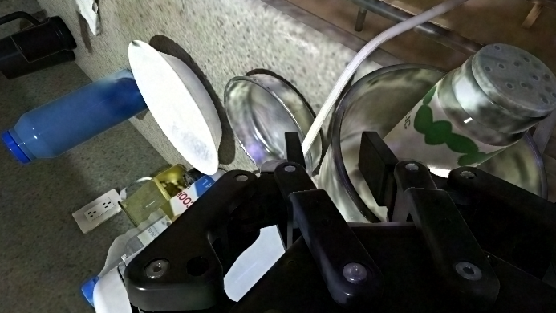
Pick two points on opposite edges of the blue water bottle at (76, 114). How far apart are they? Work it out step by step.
Physical span ≈ 10.0 cm
Edges: (66, 93), (88, 140)
Span in pixels = √((88 − 66)² + (140 − 93)²) = 52 px
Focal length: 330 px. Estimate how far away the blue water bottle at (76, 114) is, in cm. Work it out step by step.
Depth = focal length × physical span / span in pixels = 330 × 10.0 / 52 = 63.5 cm
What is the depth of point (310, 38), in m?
0.26
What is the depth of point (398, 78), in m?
0.18
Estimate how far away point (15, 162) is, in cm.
93.4
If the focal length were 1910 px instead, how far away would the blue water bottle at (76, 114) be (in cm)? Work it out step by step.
Depth = focal length × physical span / span in pixels = 1910 × 10.0 / 52 = 367.3 cm
